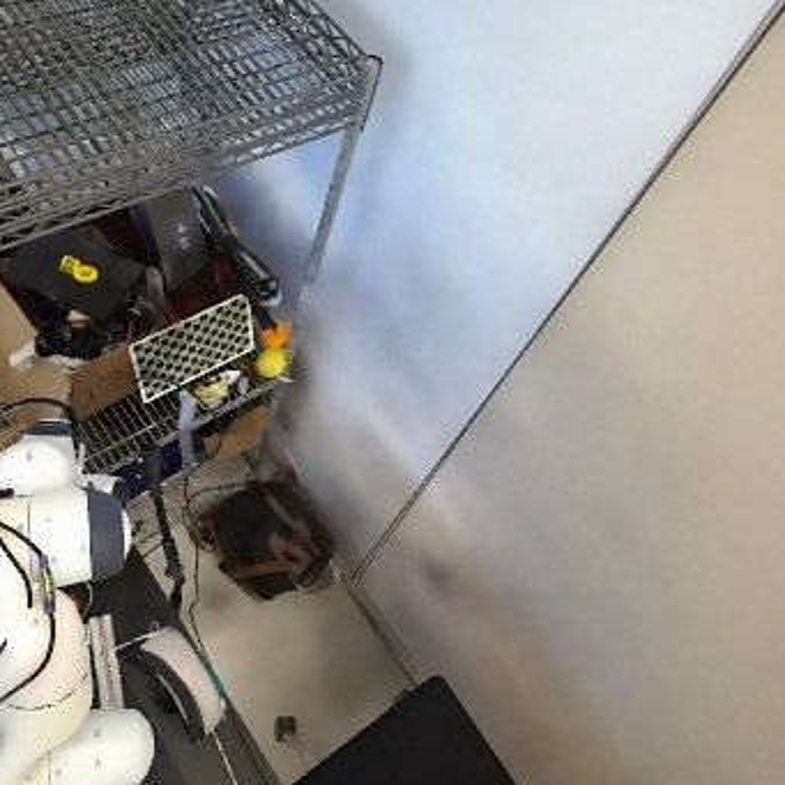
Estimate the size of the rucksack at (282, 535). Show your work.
Actual size ≈ 32.6 cm
Edges: (227, 577), (315, 512)
Apparent size = sqrt((315 - 227)^2 + (577 - 512)^2) = 109 px
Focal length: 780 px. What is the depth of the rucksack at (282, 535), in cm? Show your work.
Distance = focal length * actual size / apparent size = 780 * 32.6 / 109 = 233.3 cm
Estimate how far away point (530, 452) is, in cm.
148.3
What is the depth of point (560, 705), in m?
1.802
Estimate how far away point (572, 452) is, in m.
1.390
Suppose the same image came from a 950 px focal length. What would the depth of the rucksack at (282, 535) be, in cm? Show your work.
Distance = focal length * actual size / apparent size = 950 * 32.6 / 109 = 284.1 cm
